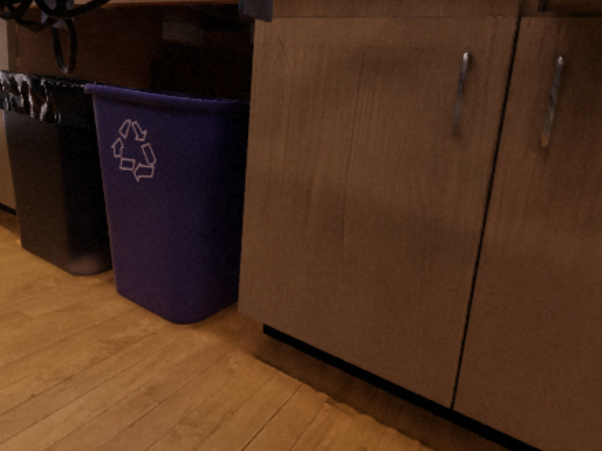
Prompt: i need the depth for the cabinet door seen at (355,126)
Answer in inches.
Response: 19.6 inches.

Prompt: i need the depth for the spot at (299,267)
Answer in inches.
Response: 25.0 inches.

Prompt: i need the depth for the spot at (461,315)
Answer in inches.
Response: 18.5 inches.

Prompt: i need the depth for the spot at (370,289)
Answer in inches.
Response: 21.8 inches.

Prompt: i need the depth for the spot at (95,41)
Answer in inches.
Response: 48.7 inches.

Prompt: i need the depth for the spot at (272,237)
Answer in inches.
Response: 25.9 inches.

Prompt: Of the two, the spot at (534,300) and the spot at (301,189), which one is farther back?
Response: The spot at (301,189).

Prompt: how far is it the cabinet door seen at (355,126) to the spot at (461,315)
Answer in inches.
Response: 12.6 inches.

